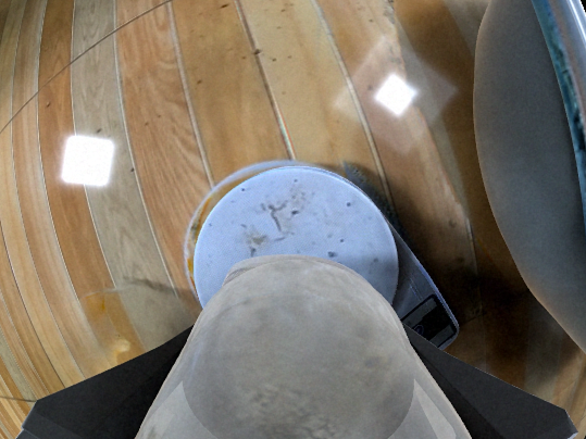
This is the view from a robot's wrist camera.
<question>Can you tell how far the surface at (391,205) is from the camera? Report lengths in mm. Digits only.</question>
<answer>209</answer>
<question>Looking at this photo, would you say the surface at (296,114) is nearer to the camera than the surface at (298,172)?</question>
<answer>no</answer>
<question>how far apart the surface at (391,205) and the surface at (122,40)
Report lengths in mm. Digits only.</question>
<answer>304</answer>
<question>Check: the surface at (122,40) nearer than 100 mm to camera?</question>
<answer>no</answer>
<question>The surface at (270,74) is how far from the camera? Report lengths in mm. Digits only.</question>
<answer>205</answer>
